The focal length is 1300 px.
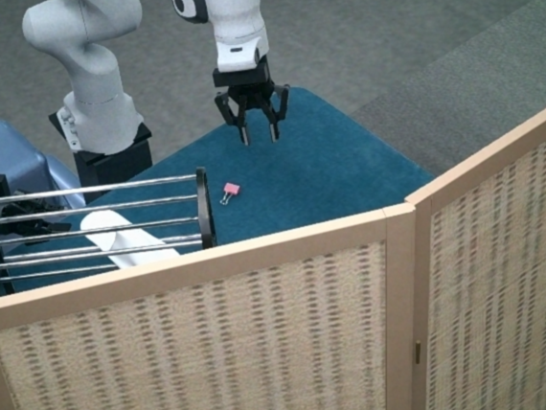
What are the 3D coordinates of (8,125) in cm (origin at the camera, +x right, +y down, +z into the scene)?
(-62.2, -18.6, 305.6)

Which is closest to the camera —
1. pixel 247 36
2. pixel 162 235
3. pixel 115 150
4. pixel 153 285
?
pixel 153 285

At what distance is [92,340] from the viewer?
1.446 meters

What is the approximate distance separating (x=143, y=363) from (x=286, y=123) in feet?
5.217

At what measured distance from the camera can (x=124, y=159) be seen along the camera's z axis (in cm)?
301.4

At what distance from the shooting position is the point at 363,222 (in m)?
1.418

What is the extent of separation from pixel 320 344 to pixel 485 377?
1.130 feet

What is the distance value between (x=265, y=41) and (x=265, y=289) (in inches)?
34.12

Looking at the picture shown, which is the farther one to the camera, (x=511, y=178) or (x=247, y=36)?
(x=247, y=36)

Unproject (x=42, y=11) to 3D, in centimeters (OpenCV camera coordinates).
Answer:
(-48.7, -41.0, 275.0)

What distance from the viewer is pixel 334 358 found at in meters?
1.575

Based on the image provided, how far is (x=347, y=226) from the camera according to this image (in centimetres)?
141.5

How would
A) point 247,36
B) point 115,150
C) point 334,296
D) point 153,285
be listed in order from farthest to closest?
point 115,150, point 247,36, point 334,296, point 153,285

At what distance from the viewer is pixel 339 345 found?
5.116ft

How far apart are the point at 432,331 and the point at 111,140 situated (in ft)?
4.897

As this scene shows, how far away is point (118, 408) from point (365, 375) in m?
0.307

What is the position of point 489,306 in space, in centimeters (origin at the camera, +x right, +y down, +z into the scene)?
(28.0, 13.1, 168.5)

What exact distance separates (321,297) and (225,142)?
5.037 ft

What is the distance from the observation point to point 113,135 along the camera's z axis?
2.966m

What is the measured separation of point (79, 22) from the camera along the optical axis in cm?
275.1

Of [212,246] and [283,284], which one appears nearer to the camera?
[283,284]

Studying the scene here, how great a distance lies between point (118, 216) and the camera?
2580mm

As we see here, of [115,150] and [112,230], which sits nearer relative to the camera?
[112,230]
